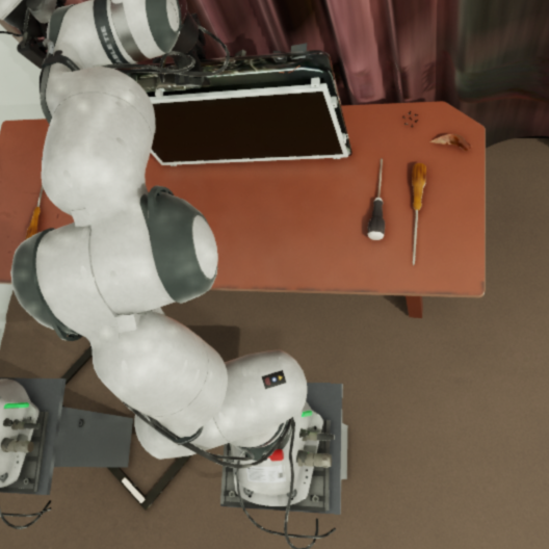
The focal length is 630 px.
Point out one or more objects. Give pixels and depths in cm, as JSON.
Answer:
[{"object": "orange handled screwdriver", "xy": [421, 173], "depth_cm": 130.3}, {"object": "black handled screwdriver", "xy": [375, 221], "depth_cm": 129.1}]

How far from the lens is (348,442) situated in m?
1.671

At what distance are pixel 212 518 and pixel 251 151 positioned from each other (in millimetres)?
976

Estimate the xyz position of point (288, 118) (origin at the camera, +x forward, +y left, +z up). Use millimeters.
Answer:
(1235, -27, 307)

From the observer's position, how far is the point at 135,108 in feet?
2.230

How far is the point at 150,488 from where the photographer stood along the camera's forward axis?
1.761m

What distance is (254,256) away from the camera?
136.8cm

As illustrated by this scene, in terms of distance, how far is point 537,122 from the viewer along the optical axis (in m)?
1.552

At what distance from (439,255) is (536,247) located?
1.856 ft

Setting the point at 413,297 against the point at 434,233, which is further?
the point at 413,297

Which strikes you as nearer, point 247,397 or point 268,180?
point 247,397

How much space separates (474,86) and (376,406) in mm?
837

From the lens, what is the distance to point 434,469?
5.262 feet

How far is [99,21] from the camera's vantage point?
0.838m

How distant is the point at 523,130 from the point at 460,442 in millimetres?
803

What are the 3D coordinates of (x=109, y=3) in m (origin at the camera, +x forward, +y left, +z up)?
(0.839, 0.220, 0.362)

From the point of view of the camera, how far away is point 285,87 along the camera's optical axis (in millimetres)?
1148

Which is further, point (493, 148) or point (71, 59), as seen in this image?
point (493, 148)
